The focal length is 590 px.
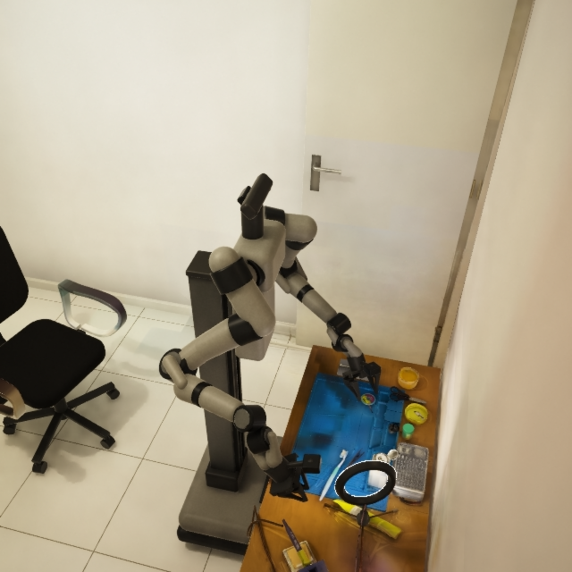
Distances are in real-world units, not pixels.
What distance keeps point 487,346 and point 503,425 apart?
30.6cm

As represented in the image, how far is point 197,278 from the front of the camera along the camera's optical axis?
5.502 feet

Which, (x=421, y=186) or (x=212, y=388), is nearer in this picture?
(x=212, y=388)

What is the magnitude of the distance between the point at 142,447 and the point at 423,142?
1.791 m

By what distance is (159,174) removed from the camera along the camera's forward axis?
9.391 feet

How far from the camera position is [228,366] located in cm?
189.1

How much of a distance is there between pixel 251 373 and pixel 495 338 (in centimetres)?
205.5

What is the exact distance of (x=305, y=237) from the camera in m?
1.745

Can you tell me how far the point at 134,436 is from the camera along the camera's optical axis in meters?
2.710

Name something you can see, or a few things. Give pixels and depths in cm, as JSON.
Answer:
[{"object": "yellow packet", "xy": [387, 526], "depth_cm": 157.5}, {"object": "office chair", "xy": [30, 365], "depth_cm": 243.6}, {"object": "ring light", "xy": [356, 501], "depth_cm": 149.8}, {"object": "soldering iron stand", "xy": [308, 568], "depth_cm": 142.6}]

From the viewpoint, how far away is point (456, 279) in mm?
2691

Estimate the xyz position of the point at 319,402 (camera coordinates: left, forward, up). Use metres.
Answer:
(-0.110, 1.933, -0.383)

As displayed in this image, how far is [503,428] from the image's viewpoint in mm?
874

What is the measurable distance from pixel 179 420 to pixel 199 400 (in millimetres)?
1375

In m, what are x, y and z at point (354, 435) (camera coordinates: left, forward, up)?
(-0.213, 1.831, -0.465)

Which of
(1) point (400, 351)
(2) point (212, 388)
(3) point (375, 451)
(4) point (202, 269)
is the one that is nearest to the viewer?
(2) point (212, 388)

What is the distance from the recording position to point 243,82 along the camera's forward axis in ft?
8.118

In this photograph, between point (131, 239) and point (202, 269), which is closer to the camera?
point (202, 269)
